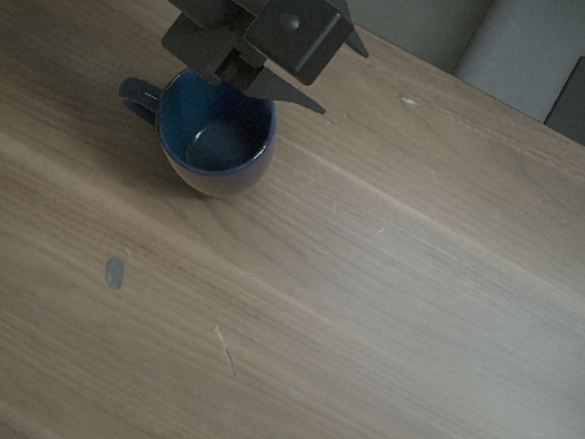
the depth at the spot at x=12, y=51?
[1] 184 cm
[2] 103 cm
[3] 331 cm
2
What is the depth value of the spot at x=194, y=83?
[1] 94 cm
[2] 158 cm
1
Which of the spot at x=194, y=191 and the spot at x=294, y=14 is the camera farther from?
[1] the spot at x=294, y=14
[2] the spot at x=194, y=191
2
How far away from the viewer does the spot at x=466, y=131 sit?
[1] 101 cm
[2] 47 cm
1
